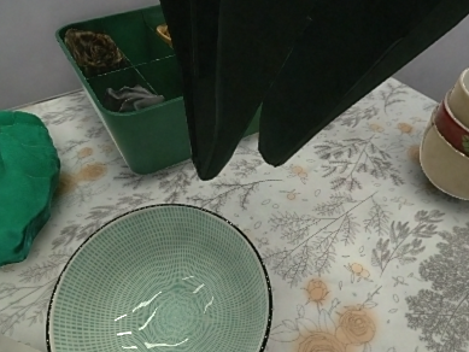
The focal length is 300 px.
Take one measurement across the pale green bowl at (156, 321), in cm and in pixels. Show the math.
Real size ≈ 11.2 cm
Edge pixels: (47, 318), (272, 318)
Size in the image = 272 - 47 = 225 px
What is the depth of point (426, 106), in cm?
41.3
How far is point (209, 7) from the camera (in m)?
0.075
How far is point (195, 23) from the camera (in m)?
0.078
